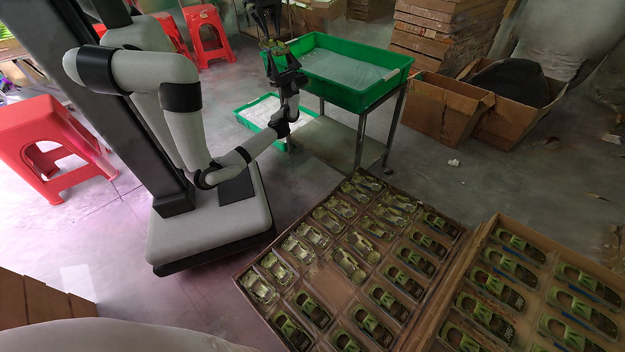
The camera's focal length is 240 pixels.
Prompt: In this photo, does the toy car shell @ (x=575, y=336) lie less than 100 cm from the point the shot was taken from? Answer in JSON.
Response: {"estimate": true}

Prompt: In this photo, does the brown cardboard box @ (x=441, y=96) lie less than 200 cm from the point the shot was taken from? Answer in JSON.
Response: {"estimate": true}

Prompt: In this photo, does the metal stand @ (x=331, y=133) lie less than 60 cm from the point the shot was taken from? Answer in JSON.
Response: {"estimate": false}

Prompt: In this photo, does the green tray @ (x=402, y=67) lie less than 170 cm from the point the shot was taken from? Answer in JSON.
Response: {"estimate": true}

Prompt: In this photo, does the red stool @ (x=27, y=128) lie less than 200 cm from the point the shot was taken from? Answer in JSON.
Response: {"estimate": true}

